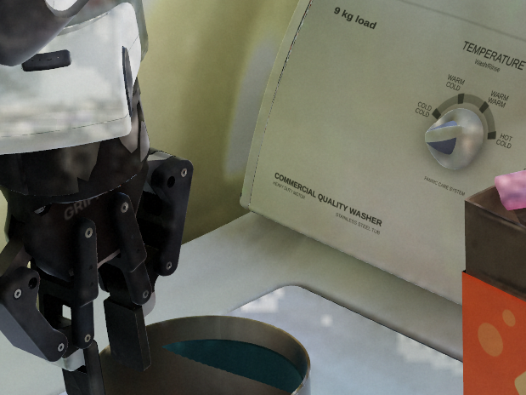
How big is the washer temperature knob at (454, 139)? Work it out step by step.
True span: about 3.5 cm
Edge pixels: (435, 157), (479, 119)
Apparent span = sqrt((479 - 435)^2 + (157 - 119)^2) = 58 px
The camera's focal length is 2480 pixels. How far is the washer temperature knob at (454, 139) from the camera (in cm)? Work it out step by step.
Depth = focal length * true span / apparent span = 2480 * 3.5 / 58 = 149.7 cm
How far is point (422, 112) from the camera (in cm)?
145.8
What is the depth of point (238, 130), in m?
1.63
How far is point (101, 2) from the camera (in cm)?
107.2
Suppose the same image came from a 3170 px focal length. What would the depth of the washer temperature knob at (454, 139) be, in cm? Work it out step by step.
Depth = focal length * true span / apparent span = 3170 * 3.5 / 58 = 191.3 cm
